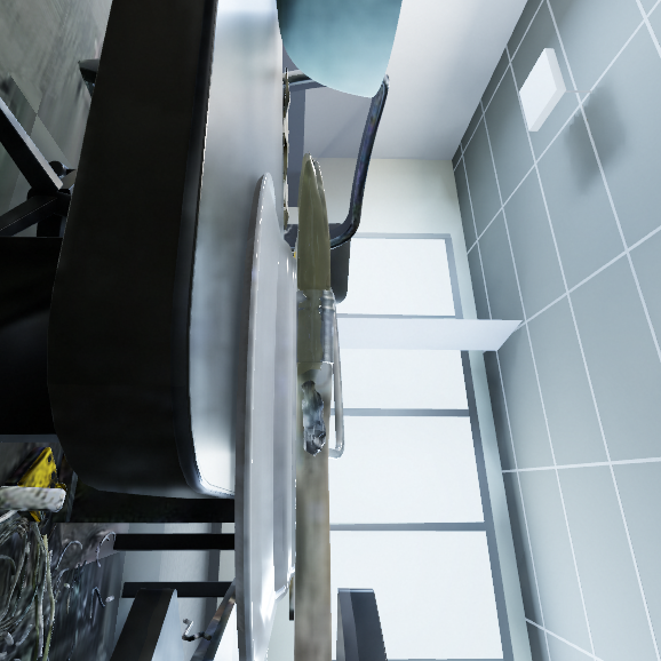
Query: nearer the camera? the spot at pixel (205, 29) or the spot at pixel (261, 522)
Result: The spot at pixel (205, 29).
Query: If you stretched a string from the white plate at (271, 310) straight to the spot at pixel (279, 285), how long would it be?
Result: 16 millimetres.
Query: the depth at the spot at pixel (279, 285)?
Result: 132 millimetres.
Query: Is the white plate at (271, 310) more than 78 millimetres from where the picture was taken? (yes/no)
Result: Yes.
